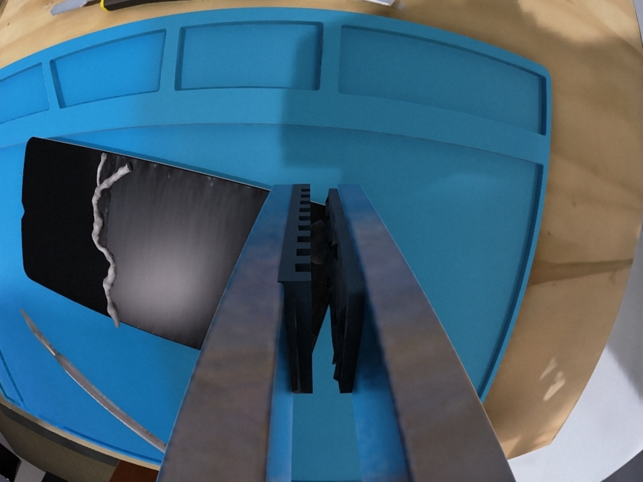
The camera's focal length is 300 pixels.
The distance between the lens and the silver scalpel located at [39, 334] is 4.7 inches.
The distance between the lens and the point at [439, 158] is 4.3 inches.
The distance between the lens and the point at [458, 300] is 4.9 inches.
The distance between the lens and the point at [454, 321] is 5.0 inches.
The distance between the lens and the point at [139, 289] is 4.5 inches.
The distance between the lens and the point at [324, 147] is 4.2 inches.
